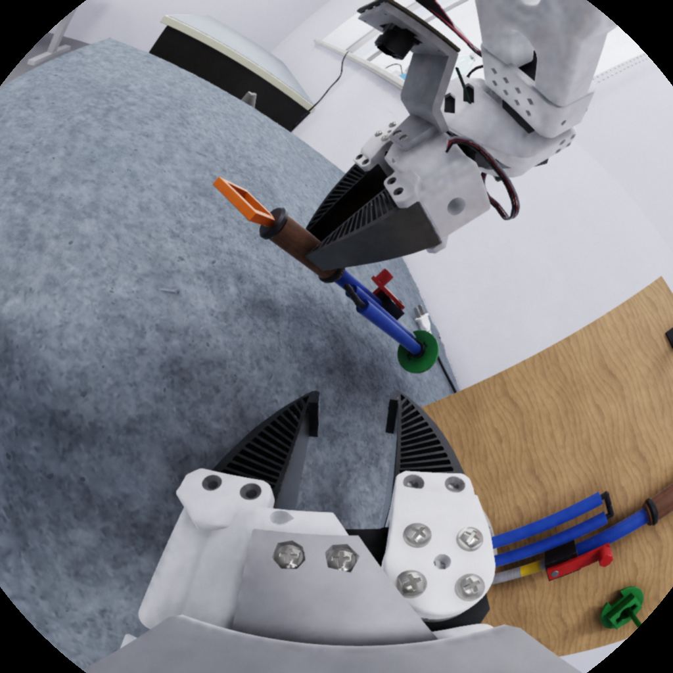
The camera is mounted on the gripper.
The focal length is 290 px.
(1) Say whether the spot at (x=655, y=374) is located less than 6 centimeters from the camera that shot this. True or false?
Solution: false
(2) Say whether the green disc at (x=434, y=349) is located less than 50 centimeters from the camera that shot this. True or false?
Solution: true
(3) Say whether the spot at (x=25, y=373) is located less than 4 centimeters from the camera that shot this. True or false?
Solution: false
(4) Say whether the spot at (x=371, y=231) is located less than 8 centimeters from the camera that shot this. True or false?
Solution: false
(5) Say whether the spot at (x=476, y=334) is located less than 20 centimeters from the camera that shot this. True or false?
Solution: false
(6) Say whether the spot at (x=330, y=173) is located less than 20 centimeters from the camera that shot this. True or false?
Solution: false
